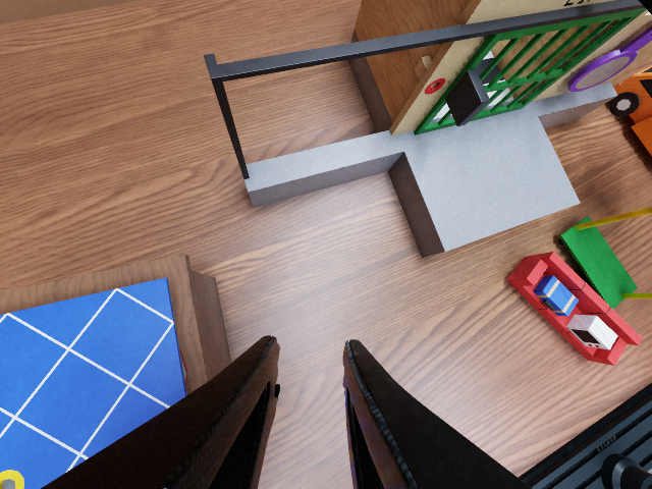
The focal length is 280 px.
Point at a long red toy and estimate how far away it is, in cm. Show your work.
Location: (530, 279)
Edges: (554, 327), (592, 289)
Size in the image = sqrt((592 - 554)^2 + (327 - 289)^2) = 54 px
Physical size: about 6.4 cm
Distance from the camera = focal length * physical size / size in the image = 280 * 6.4 / 54 = 33.2 cm
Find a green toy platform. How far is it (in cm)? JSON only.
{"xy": [584, 238], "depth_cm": 38.0}
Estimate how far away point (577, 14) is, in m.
0.21
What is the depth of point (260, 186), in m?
0.28
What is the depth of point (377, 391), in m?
0.06
